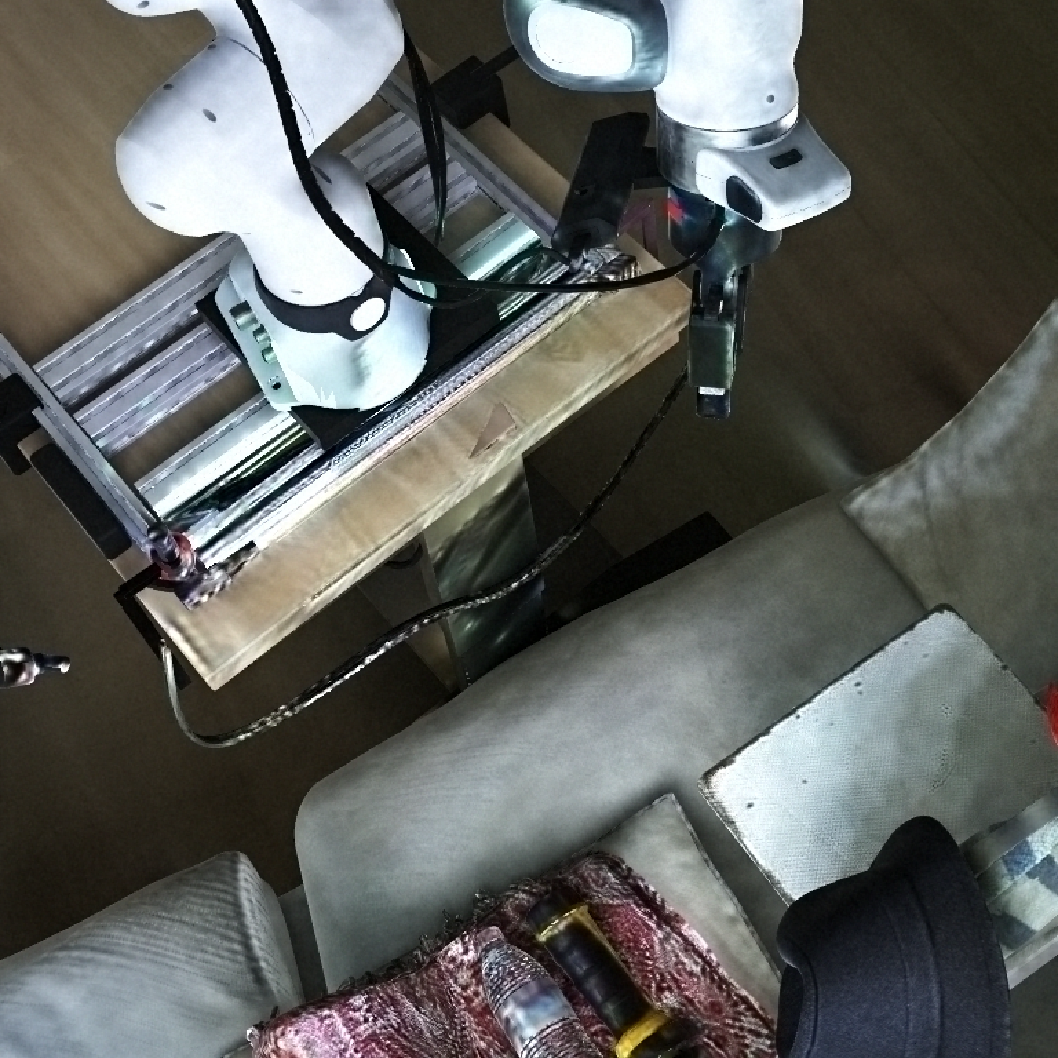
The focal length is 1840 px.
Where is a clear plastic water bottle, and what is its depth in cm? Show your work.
Location: (551, 1027)
Edge pixels: (501, 1028), (560, 990)
Apparent size = √((560 - 501)² + (1028 - 990)²) = 70 px
Actual size ≈ 6.2 cm
Distance = focal length · actual size / apparent size = 1840 · 6.2 / 70 = 163.0 cm
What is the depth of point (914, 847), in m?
1.29
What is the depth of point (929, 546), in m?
1.88
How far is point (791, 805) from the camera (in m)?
1.57
